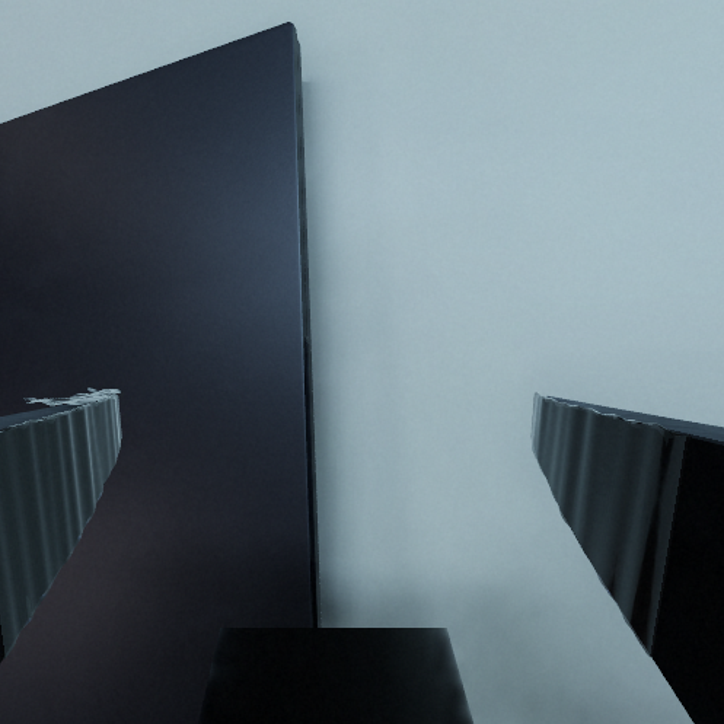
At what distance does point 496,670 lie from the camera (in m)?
0.157

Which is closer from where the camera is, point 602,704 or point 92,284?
point 602,704

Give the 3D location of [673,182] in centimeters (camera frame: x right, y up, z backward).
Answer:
(9.7, 5.7, -16.9)

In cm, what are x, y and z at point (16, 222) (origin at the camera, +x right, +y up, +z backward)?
(-15.5, 6.3, -21.9)

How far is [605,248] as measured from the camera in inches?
6.75

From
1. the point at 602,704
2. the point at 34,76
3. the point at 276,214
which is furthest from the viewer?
the point at 34,76

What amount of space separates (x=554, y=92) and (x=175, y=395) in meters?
0.172

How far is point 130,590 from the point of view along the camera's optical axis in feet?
0.545

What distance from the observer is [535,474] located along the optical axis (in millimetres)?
164

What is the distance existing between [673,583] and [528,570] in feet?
0.289

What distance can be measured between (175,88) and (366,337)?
135 mm

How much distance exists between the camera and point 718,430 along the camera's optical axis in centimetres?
7.7

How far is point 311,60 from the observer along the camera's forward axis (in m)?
0.223

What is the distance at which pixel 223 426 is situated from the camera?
0.169 m

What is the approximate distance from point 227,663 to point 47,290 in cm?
22.8

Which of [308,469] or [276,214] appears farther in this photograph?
[276,214]

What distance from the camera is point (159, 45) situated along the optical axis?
0.255 meters

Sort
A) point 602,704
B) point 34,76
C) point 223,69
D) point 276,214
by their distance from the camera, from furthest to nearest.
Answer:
point 34,76
point 223,69
point 276,214
point 602,704

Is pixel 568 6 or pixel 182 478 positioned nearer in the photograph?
pixel 182 478

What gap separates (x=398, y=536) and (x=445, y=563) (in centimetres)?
1.6

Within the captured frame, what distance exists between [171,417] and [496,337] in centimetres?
11.3

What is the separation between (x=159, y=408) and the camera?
0.178 m

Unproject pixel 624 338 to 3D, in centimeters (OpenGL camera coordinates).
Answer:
(7.9, 0.7, -16.4)
